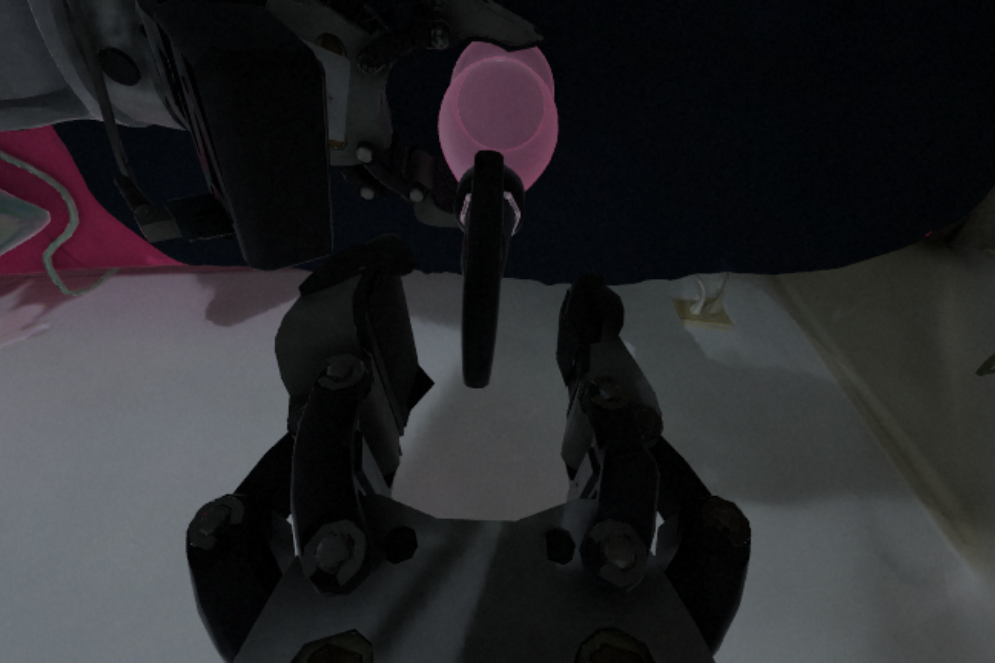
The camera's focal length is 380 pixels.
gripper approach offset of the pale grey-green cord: 7.6 inches
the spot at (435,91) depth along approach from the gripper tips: 7.6 inches
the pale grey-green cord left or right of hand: left
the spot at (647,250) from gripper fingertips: 10.7 inches
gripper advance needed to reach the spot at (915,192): 7.6 inches
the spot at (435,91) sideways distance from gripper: 1.6 inches left
